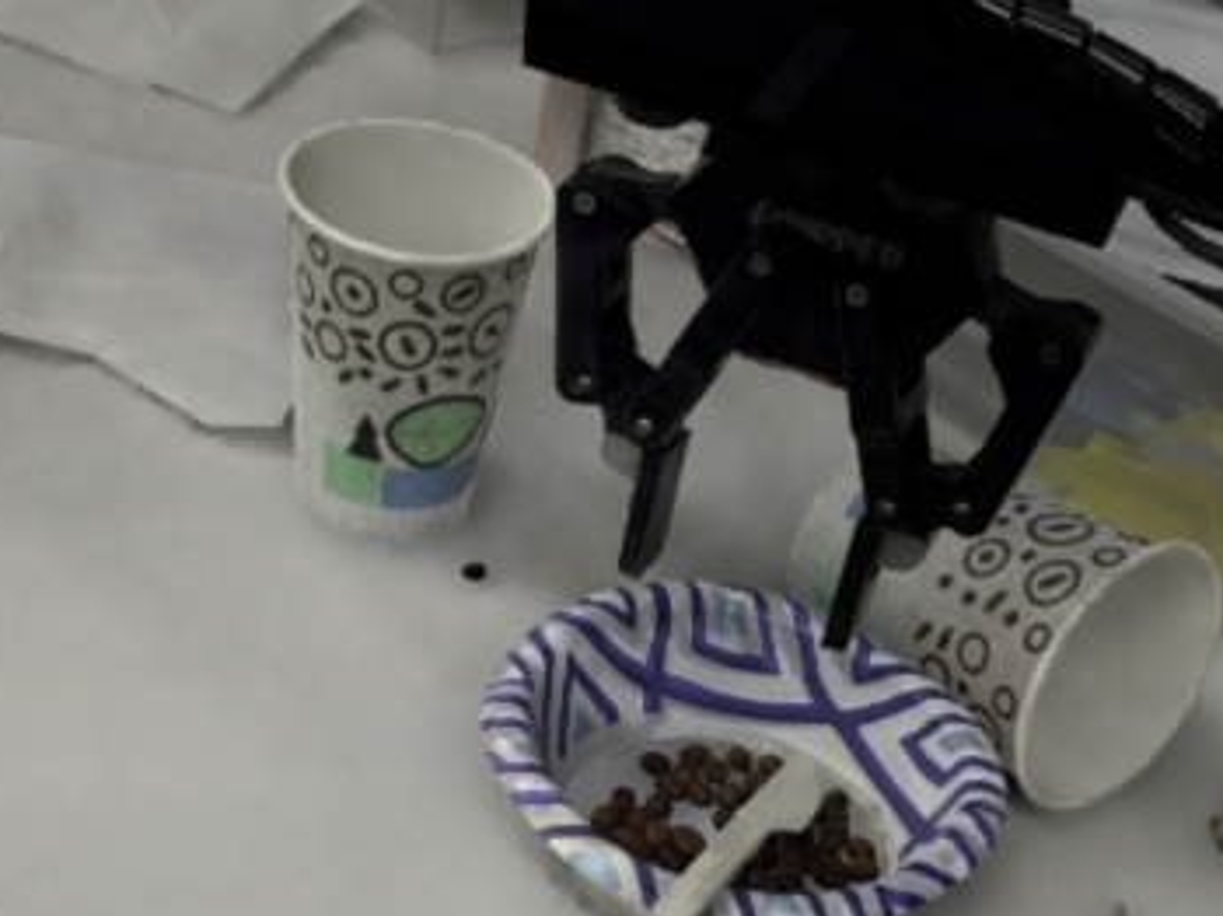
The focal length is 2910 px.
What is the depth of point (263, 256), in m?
1.08
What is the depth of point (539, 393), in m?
1.04
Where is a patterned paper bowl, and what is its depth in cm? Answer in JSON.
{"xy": [822, 711], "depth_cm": 88.3}
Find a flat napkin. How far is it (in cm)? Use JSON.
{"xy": [214, 263], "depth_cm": 107.3}
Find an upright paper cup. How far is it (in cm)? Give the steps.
Position in the image: (403, 235)
Edges: (417, 118), (417, 541)
Span in the image = 541 - 118 = 423 px
Physical span ≈ 13.6 cm
Depth = focal length * physical span / span in the image = 2910 * 13.6 / 423 = 93.6 cm
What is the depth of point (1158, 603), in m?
0.90
